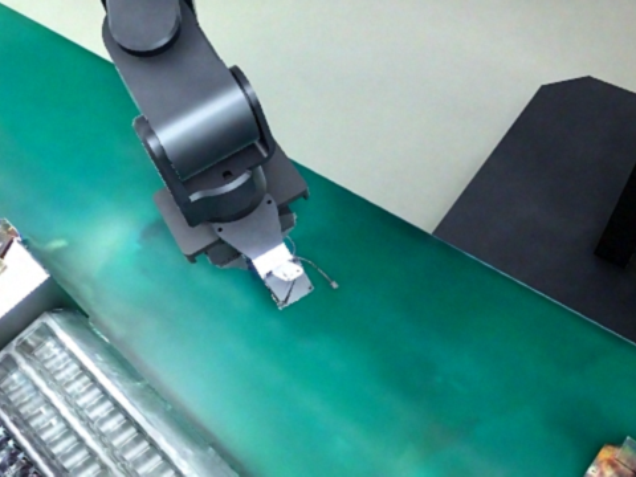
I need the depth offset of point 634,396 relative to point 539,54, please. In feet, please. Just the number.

-3.8

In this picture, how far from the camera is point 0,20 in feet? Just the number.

2.6

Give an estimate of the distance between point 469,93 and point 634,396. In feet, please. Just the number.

4.0

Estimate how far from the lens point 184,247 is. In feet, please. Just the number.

1.6

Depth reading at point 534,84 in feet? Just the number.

5.3

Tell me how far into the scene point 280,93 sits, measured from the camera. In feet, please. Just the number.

5.6

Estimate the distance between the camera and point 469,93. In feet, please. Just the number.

5.4

